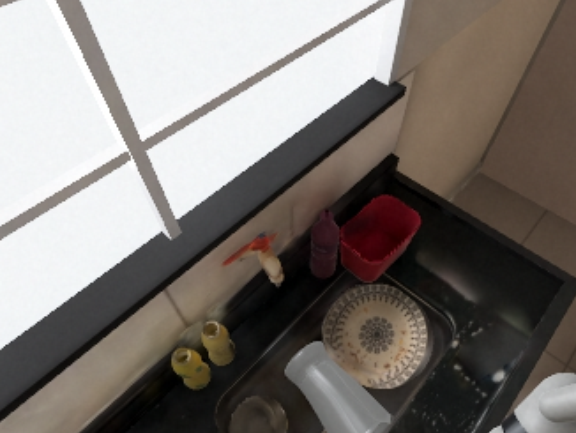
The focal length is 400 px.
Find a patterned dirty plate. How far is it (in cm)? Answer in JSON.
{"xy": [370, 324], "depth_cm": 101.9}
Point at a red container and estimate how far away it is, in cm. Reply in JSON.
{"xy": [387, 241], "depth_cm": 106.1}
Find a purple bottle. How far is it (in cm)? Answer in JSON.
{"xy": [324, 241], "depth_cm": 86.2}
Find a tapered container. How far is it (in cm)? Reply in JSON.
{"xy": [340, 410], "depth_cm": 84.0}
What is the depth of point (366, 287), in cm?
104.2
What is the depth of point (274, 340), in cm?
91.2
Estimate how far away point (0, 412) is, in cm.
49.9
